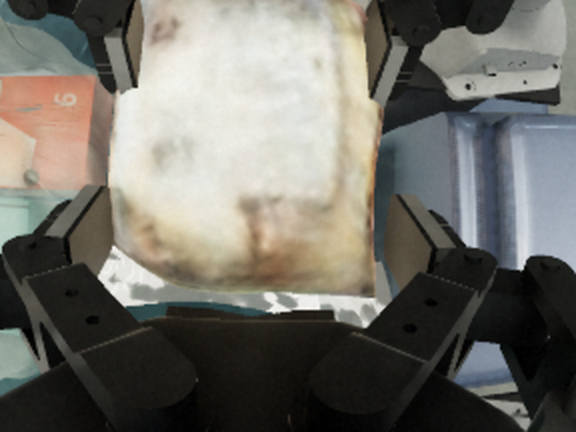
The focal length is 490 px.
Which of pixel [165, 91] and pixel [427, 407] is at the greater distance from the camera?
pixel [165, 91]
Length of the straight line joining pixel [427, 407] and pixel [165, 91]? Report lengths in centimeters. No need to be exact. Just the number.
12
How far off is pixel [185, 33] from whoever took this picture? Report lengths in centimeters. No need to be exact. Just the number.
14
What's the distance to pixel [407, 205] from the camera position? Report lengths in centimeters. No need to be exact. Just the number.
14
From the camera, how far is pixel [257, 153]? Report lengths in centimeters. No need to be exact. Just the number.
14
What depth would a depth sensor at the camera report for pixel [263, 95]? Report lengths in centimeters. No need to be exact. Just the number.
14
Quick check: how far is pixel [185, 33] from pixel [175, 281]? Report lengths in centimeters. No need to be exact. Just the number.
8
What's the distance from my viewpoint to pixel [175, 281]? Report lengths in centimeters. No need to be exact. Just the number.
15
